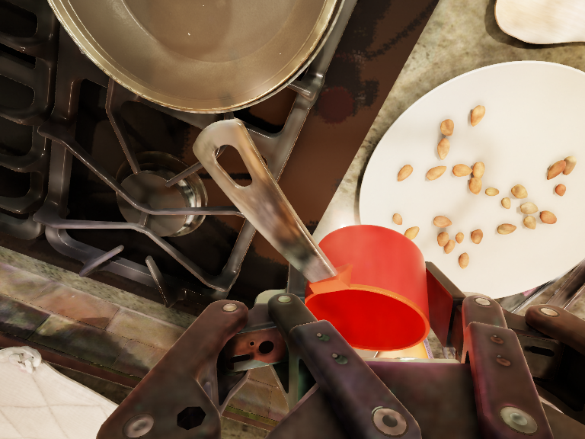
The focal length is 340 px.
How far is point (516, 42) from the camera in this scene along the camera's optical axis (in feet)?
0.98

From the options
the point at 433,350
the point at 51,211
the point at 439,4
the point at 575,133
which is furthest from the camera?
the point at 433,350

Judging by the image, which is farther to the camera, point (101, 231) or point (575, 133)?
point (101, 231)

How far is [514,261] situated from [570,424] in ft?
1.22

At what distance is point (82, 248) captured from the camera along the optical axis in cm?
41.3

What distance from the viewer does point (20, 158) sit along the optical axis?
1.125 ft

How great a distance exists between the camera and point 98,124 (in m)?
0.36

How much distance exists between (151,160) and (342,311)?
0.29 meters

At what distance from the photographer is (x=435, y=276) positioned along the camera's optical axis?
0.470 ft

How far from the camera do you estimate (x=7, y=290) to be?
0.44 meters

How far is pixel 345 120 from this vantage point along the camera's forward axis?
339mm

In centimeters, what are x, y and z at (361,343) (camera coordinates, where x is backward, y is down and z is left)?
(-16.2, 5.9, -3.3)

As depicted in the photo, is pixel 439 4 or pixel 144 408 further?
pixel 439 4

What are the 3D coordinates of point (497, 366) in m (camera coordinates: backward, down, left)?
(-0.081, 0.035, -0.048)

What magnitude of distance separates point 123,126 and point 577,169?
1.432ft

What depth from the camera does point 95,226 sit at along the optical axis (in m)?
0.36

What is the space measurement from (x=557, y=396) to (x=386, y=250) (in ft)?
0.23

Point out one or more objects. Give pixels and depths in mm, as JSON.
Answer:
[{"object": "red measuring cup", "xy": [368, 307], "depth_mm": 174}, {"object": "grate", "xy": [276, 156], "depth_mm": 335}]
